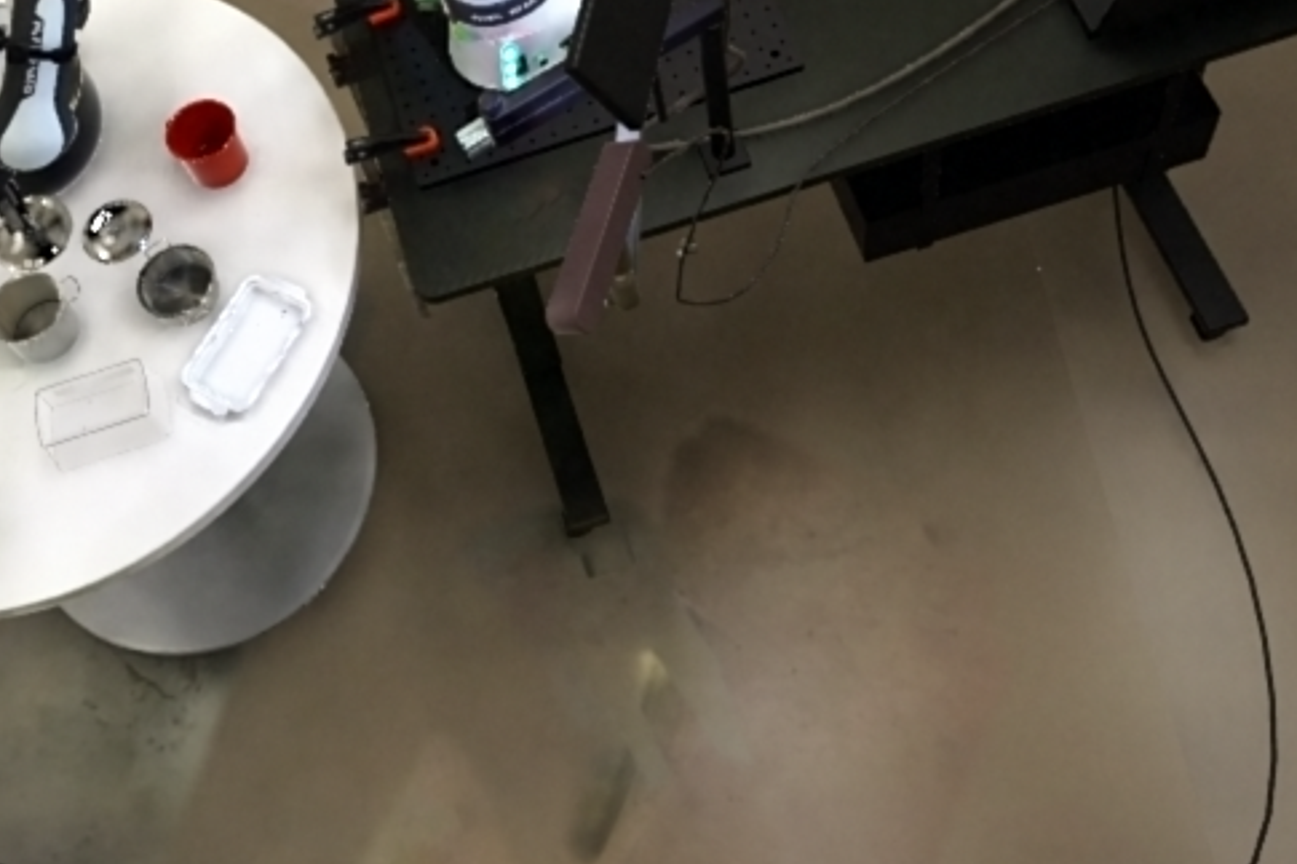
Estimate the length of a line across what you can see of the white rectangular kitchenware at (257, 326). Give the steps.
Real size ≈ 18.1 cm
Opposite edges: (204, 406), (288, 281)
Size in pixels = sqrt((288 - 204)^2 + (406 - 281)^2) = 151 px
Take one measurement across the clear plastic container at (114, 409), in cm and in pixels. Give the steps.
Real size ≈ 15.4 cm
Opposite edges: (37, 435), (165, 393)
Size in pixels = sqrt((165 - 37)^2 + (435 - 393)^2) = 135 px
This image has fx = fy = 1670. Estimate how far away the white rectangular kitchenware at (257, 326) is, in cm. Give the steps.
Depth = focal length * real size / size in pixels = 1670 * 18.1 / 151 = 200.2 cm
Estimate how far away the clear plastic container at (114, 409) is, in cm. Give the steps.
Depth = focal length * real size / size in pixels = 1670 * 15.4 / 135 = 190.5 cm
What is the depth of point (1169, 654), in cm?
230.3
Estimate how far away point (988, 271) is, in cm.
263.0
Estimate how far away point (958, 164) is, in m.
2.12
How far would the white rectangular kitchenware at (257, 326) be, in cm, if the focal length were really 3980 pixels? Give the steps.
Depth = focal length * real size / size in pixels = 3980 * 18.1 / 151 = 477.1 cm
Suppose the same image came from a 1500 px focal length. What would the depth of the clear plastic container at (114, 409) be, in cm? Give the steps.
Depth = focal length * real size / size in pixels = 1500 * 15.4 / 135 = 171.1 cm
